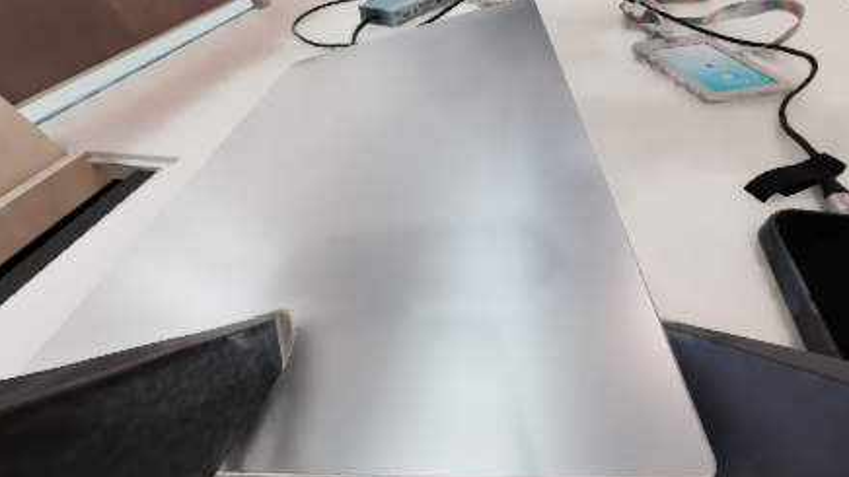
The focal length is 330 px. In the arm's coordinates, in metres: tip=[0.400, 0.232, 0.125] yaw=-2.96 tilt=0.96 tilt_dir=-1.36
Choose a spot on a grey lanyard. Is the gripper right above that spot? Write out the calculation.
Grey lanyard: pixel (641, 14)
Spot straight below the gripper: (458, 373)
Gap right in the image: about 0.186 m
Gap up in the image: about 0.357 m
Image right, in the arm's axes = (cos(yaw), sin(yaw)) = (cos(-2.96), sin(-2.96)) = (-0.984, -0.181)
Image up, in the arm's axes = (-sin(yaw), cos(yaw)) = (0.181, -0.984)
Move = gap right * image right + gap up * image up = 0.186 * (-0.984, -0.181) + 0.357 * (0.181, -0.984) = (-0.118, -0.385) m
Target = tip + move = (0.400, 0.232) + (-0.118, -0.385) = (0.282, -0.153) m
Length of the move = sqrt((-0.118)^2 + (-0.385)^2) = 0.403 m
Lined up (within 0.02 m)? 0.403 >= 0.02, so no
